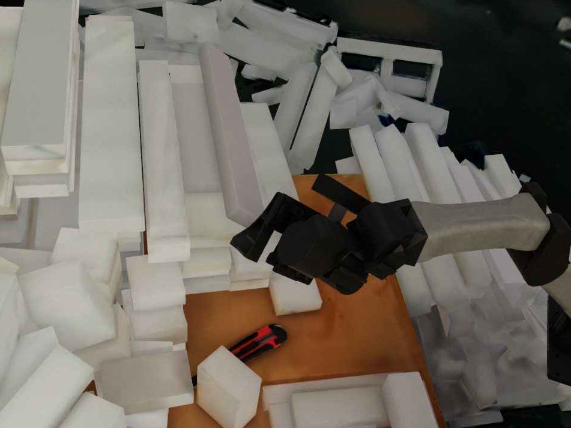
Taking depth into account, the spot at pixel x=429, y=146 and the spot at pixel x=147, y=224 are 33 inches apart.
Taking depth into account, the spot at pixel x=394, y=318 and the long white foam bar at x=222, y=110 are 19 inches apart.
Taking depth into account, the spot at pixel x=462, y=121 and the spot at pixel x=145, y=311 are 82 inches apart.
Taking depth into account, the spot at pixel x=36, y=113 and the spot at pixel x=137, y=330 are 14 inches apart.
